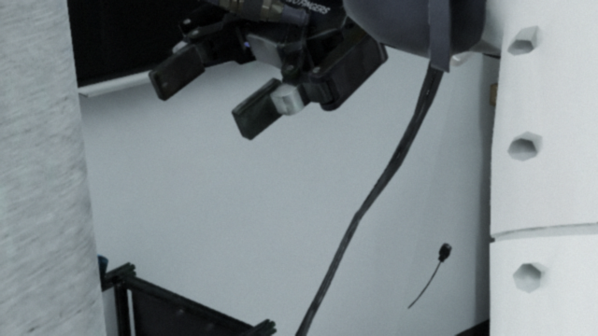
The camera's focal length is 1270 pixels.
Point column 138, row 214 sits 88.8 in from the camera.
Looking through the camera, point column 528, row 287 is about 13.1 in away.
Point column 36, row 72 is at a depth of 28.6 in.
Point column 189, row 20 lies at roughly 33.6 in from the camera.
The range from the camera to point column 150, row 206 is 89.3 in.
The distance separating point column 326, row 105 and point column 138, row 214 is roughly 60.1 in.
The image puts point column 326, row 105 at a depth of 30.1 in.
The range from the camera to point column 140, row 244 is 89.7 in.
